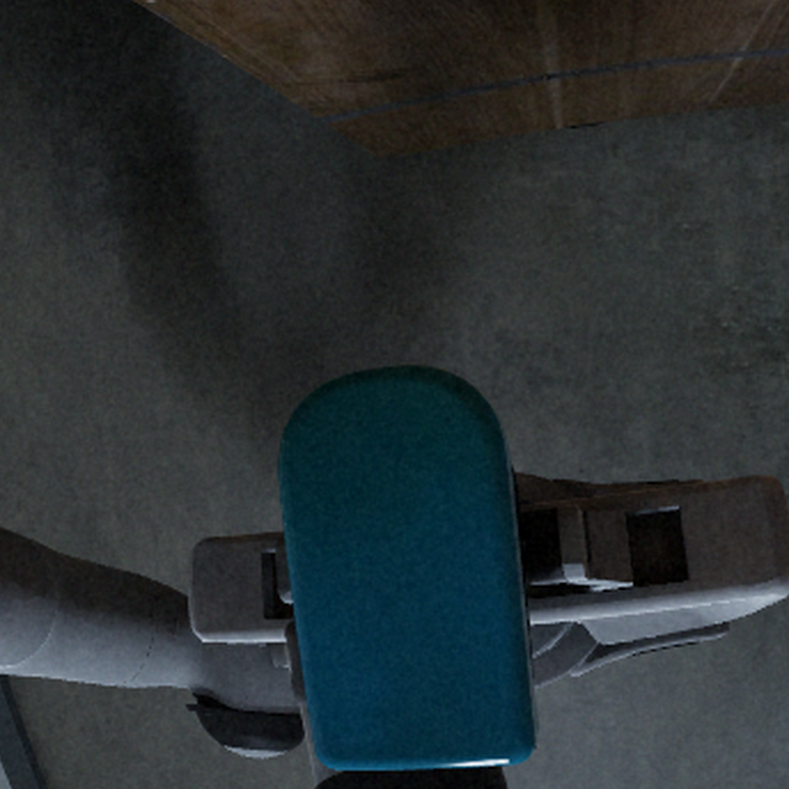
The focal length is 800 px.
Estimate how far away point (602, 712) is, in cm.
100.5
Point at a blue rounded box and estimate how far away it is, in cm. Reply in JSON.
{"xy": [411, 487], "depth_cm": 17.0}
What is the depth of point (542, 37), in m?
0.56
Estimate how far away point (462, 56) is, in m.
0.58
